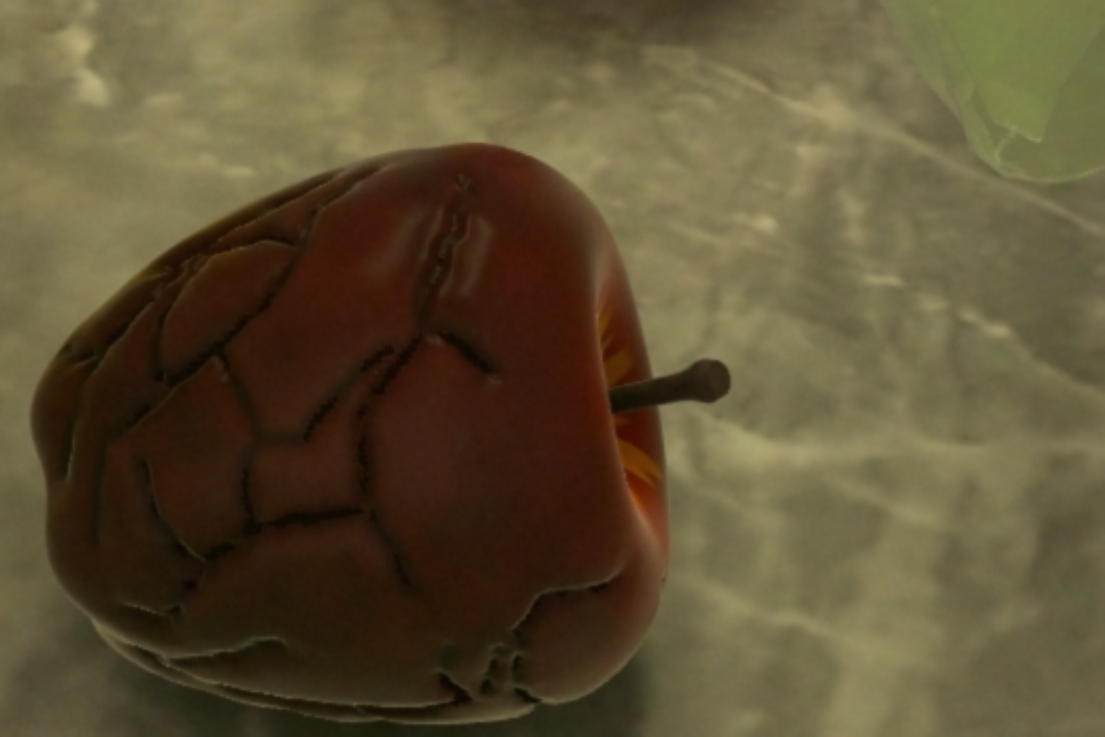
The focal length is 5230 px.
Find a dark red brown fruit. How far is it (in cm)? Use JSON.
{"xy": [458, 446], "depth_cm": 54.7}
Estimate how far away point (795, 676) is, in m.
0.594
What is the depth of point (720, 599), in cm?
60.4
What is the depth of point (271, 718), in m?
0.590
